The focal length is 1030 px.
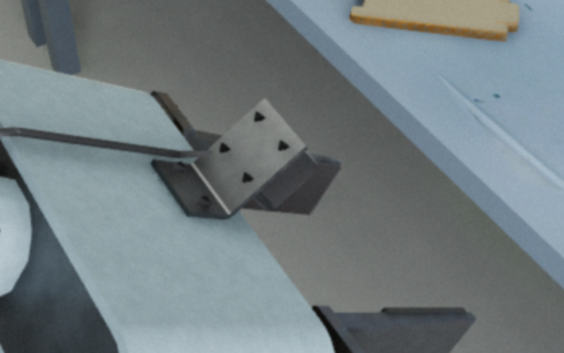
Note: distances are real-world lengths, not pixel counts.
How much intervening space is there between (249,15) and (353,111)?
1.108 ft

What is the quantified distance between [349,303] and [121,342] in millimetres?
1314

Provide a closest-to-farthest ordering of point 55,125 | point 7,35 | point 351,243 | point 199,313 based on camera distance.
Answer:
point 199,313 → point 55,125 → point 351,243 → point 7,35

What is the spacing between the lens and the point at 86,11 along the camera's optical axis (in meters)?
2.051

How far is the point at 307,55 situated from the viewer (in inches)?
77.23

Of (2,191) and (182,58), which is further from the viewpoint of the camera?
(182,58)

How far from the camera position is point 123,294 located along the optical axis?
27.8 cm

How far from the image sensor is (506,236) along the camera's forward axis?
165.6cm

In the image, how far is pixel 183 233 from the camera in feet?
1.058

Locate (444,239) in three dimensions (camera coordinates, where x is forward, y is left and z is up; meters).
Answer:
(1.652, -0.261, -0.100)

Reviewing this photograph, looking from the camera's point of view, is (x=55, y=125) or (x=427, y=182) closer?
(x=55, y=125)

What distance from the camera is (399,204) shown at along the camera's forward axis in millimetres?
1703

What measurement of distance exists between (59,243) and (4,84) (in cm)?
7.5

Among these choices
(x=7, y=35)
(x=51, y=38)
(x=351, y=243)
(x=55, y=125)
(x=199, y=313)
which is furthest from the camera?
(x=7, y=35)

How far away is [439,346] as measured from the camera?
0.404 m

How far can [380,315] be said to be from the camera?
0.366 meters

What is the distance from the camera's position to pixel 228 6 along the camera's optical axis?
6.780 feet

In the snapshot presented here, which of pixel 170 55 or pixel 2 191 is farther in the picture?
pixel 170 55

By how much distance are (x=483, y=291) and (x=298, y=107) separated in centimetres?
49.9

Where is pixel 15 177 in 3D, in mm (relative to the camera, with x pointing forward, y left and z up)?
(307, 80, 0)

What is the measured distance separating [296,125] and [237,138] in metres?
1.478

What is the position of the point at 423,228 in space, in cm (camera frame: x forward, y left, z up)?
(166.7, -22.8, -8.4)

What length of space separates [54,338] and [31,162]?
55 mm
